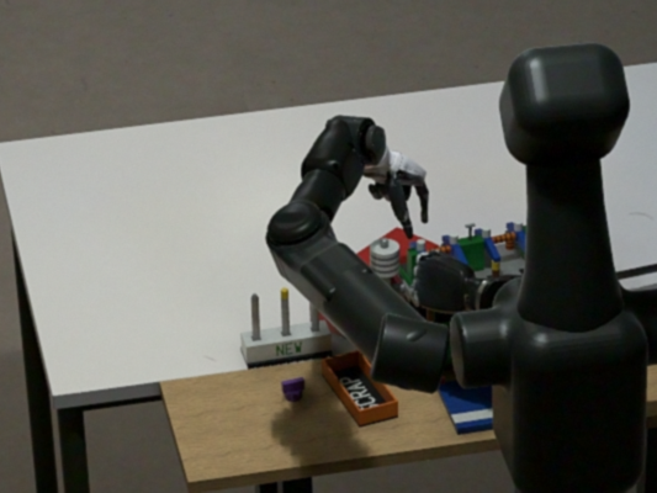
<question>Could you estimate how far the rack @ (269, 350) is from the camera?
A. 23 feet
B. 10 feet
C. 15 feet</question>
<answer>C.</answer>
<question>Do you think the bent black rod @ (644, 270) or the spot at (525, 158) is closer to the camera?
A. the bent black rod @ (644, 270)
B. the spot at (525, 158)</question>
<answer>B.</answer>
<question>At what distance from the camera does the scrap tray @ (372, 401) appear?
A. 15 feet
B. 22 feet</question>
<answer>A.</answer>
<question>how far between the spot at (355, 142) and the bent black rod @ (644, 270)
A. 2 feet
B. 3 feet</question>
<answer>A.</answer>
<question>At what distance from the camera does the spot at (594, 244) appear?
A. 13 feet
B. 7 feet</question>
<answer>A.</answer>
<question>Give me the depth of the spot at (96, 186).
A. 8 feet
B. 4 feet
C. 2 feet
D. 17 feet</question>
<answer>D.</answer>
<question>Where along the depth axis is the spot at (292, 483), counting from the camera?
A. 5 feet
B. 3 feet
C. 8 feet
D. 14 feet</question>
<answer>D.</answer>
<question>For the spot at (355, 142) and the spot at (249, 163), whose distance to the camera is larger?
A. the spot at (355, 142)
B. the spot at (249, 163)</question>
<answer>B.</answer>
